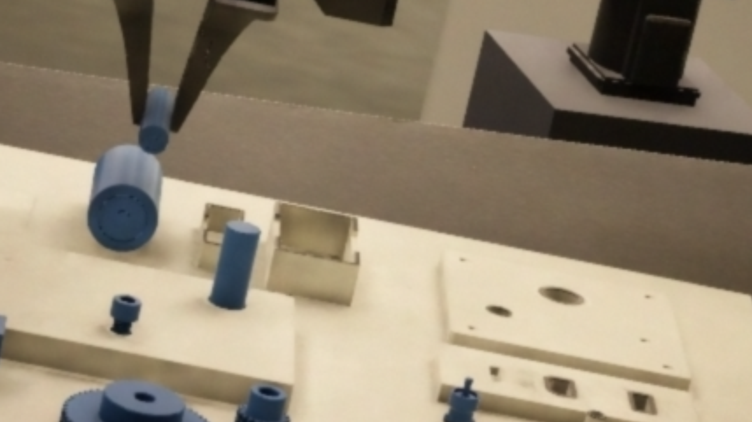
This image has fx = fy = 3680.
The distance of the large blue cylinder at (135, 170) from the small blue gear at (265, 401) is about 0.23 m.
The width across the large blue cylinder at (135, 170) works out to 0.03 m.
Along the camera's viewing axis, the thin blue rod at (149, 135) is 1.66 m out.
